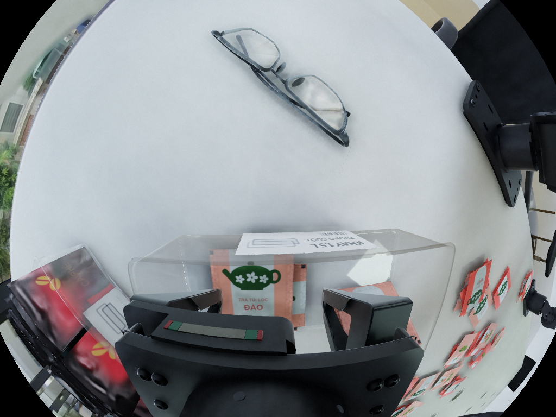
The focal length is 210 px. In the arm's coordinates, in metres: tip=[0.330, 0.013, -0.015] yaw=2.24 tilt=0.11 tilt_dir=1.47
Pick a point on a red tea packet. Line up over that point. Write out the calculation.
Red tea packet: at (475, 278)
Spot straight below the gripper: (271, 291)
Error right in the image ≈ 0.281 m
Error up in the image ≈ -0.033 m, ignoring height (the point only appears above the landing spot because of the viewpoint)
Image right, in the arm's axes = (cos(yaw), sin(yaw)) = (cos(2.24), sin(2.24)) = (-0.620, 0.784)
Image up, in the arm's axes = (-sin(yaw), cos(yaw)) = (-0.784, -0.620)
Move = error right × image right + error up × image up = 0.281 × (-0.620, 0.784) + (-0.033) × (-0.784, -0.620) = (-0.148, 0.241) m
New position = tip + move = (0.330, 0.013) + (-0.148, 0.241) = (0.182, 0.254) m
Distance to move = √((-0.148)² + 0.241²) = 0.283 m
Lined up already (within 0.02 m)? 0.283 ≥ 0.02, so no
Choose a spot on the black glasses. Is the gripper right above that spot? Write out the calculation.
Black glasses: at (304, 88)
Spot straight below the gripper: (271, 291)
Error right in the image ≈ 0.024 m
Error up in the image ≈ 0.158 m
Image right, in the arm's axes = (cos(yaw), sin(yaw)) = (cos(2.24), sin(2.24)) = (-0.620, 0.784)
Image up, in the arm's axes = (-sin(yaw), cos(yaw)) = (-0.784, -0.620)
Move = error right × image right + error up × image up = 0.024 × (-0.620, 0.784) + 0.158 × (-0.784, -0.620) = (-0.139, -0.079) m
New position = tip + move = (0.330, 0.013) + (-0.139, -0.079) = (0.191, -0.066) m
Distance to move = √((-0.139)² + (-0.079)²) = 0.160 m
Lined up (within 0.02 m)? 0.160 ≥ 0.02, so no
